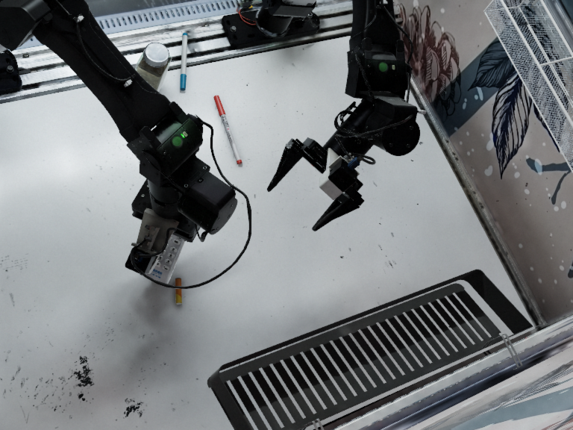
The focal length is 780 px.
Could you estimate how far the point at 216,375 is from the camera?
86.9 cm

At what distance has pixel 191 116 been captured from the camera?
102.3cm

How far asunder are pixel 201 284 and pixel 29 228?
0.401 m

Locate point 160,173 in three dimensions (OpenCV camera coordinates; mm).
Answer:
(-160, -53, 991)

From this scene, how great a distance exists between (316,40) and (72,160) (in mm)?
584

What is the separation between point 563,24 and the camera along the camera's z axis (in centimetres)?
130.7

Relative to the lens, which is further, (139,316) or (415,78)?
(415,78)

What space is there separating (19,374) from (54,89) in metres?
0.500

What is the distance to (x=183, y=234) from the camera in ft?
3.752

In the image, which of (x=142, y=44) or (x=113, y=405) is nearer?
(x=113, y=405)

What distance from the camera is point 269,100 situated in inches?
59.13

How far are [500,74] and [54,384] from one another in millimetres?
985

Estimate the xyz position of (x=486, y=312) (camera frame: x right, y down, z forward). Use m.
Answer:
(0.378, 0.184, 1.473)

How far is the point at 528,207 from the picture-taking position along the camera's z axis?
153.2 cm

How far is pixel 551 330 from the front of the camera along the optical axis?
3.226 ft

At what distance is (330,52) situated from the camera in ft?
5.254

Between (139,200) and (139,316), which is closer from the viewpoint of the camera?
(139,200)
